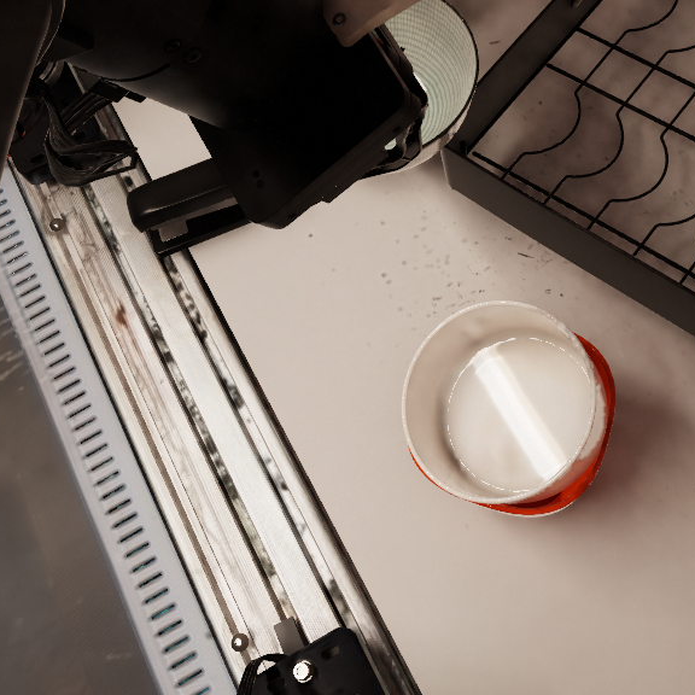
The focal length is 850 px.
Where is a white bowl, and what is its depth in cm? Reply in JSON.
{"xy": [491, 433], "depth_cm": 48.7}
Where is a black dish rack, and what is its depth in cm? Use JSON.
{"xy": [491, 105], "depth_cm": 58.4}
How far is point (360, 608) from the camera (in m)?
0.515
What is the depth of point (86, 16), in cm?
18.7
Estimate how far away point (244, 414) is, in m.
0.582
